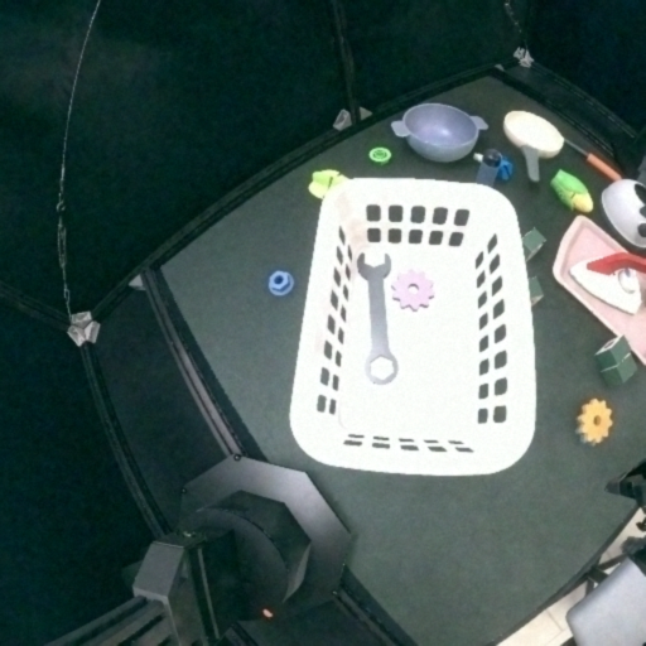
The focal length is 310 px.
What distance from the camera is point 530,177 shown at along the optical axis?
1.170ft

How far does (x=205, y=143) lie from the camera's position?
366 millimetres

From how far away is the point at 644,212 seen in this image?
272 mm

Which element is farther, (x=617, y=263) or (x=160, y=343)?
(x=160, y=343)

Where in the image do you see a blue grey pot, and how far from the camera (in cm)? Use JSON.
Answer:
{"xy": [428, 125], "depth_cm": 44.4}

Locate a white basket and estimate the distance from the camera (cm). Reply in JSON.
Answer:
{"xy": [414, 406], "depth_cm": 32.6}

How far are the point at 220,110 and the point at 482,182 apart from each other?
38.4 centimetres

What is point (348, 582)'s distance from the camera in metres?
0.276

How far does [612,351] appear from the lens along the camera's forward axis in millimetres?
264

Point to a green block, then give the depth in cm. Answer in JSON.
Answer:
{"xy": [625, 366], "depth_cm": 25.5}

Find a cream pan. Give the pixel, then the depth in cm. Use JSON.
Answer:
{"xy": [543, 139], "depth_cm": 41.7}

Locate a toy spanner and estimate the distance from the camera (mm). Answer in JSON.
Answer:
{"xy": [381, 331], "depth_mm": 349}

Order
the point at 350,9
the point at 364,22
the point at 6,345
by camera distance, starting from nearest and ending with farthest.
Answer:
the point at 6,345
the point at 350,9
the point at 364,22

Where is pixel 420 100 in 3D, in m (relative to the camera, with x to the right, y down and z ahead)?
(0.192, -0.437, 0.490)

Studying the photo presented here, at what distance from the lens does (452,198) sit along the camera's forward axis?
0.958 ft

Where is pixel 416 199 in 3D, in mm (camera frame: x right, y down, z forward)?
(99, -129, 304)

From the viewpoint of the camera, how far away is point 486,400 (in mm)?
275

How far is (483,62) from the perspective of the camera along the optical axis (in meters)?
0.495

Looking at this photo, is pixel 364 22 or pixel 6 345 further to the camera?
pixel 364 22

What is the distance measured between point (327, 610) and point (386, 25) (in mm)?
823

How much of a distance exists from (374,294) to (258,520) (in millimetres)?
272

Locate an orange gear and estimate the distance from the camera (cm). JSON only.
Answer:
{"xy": [596, 435], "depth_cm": 25.4}

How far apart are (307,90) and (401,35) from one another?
20.6 cm
